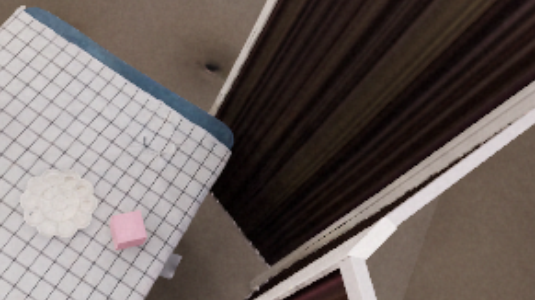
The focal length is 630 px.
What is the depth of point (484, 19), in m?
1.018
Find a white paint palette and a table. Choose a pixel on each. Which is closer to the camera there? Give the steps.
White paint palette: at (63, 207), depth ≈ 155.0 cm
Table: at (129, 72), depth ≈ 175.0 cm
Compare the depths: 155.0 < 175.0
Closer to the camera: white paint palette
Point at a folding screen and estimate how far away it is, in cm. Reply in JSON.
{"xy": [396, 94], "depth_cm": 126.6}
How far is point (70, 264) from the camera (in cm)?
150.5
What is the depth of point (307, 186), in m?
1.715
